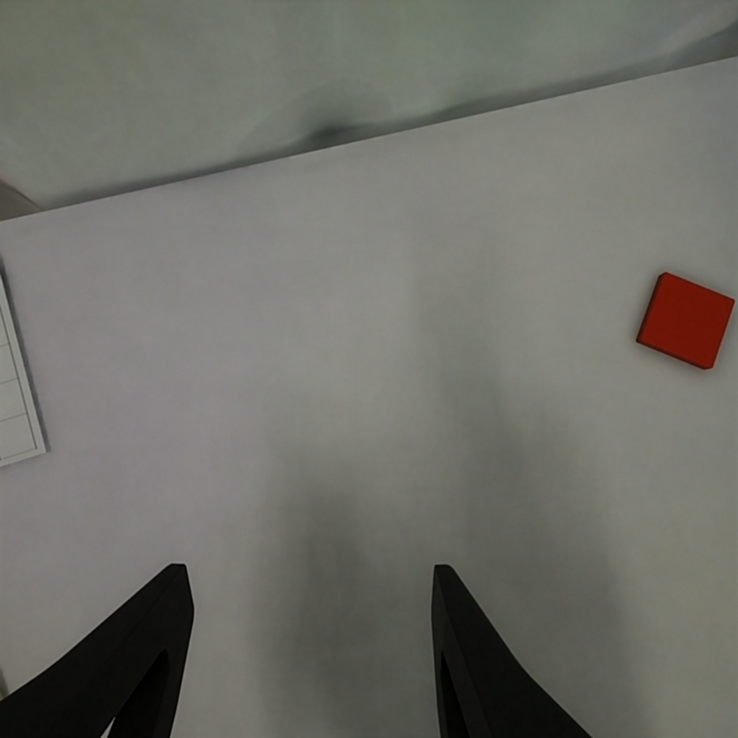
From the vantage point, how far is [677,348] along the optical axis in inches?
7.78

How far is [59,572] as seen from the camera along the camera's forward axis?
18.8 centimetres

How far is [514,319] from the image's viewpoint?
0.663 ft

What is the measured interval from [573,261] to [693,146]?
0.205ft

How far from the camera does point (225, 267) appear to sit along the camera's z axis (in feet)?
0.661

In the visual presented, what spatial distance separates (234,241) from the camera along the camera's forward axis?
0.203m

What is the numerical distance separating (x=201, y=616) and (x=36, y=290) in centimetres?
12.1

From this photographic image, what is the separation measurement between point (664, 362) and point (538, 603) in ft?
0.300

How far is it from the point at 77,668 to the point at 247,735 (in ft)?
0.418

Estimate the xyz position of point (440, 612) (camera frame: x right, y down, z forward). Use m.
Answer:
(0.012, 0.042, 0.102)

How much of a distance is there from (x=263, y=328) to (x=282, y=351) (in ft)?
0.034

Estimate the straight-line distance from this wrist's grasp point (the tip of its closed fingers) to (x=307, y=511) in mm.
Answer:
77

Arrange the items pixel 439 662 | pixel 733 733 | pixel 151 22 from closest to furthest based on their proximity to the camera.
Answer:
pixel 439 662 → pixel 151 22 → pixel 733 733

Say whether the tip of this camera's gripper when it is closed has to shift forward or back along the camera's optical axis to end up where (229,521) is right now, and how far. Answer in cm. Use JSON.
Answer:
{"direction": "forward", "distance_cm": 7.5}

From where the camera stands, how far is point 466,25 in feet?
0.578

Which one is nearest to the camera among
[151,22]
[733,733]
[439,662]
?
[439,662]

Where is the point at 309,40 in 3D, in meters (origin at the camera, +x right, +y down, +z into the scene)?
(-0.017, -0.091, 0.164)

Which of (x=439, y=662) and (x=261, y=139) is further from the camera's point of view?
(x=261, y=139)

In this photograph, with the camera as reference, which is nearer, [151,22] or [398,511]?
[151,22]

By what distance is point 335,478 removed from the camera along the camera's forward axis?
19.4 centimetres

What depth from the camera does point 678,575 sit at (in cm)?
19.3

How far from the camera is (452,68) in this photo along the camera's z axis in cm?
19.2

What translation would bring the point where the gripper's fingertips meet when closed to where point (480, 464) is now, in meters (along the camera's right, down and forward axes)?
(0.048, -0.011, 0.080)

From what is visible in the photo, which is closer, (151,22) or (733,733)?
(151,22)

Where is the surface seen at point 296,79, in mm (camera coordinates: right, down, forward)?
(-22, -86, 176)

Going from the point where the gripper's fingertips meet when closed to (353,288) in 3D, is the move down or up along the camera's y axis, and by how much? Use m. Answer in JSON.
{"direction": "up", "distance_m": 0.070}

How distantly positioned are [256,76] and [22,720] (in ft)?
0.523
